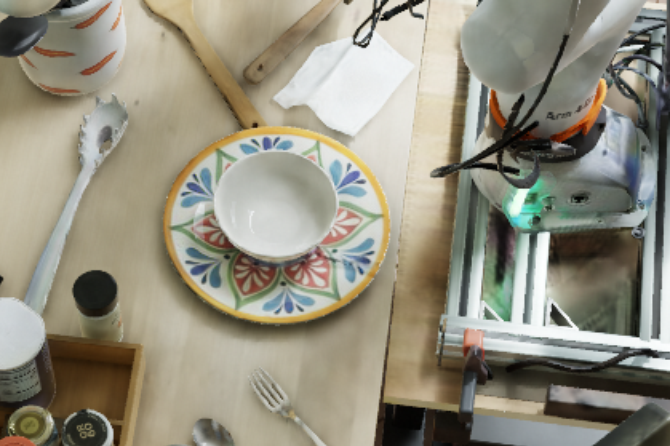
Determine the physical width of the white bowl located at (280, 202).
=> 0.5 feet.
Which one's further back, the canister located at (2, 357) or the wooden spoon located at (258, 72)?
=> The wooden spoon.
How far away does the metal spoon located at (215, 442) sit from the point where this was shot?
=> 6.7 feet.
